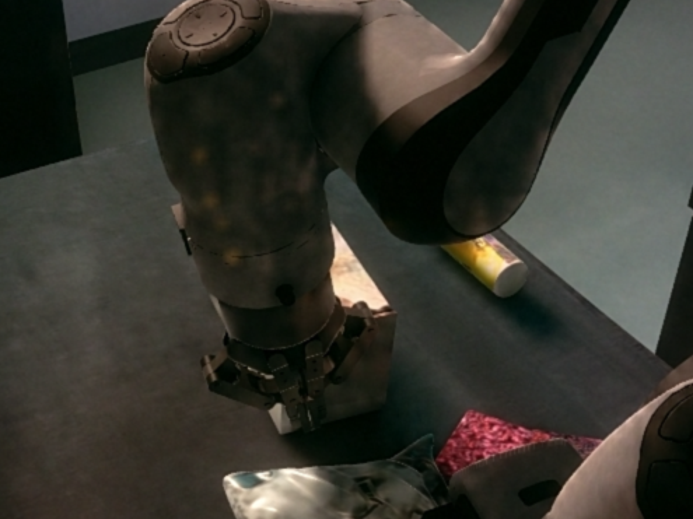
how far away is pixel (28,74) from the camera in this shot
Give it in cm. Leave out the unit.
232.8

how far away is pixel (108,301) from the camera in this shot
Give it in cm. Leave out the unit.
100.6

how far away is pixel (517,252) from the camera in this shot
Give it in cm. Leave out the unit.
108.3

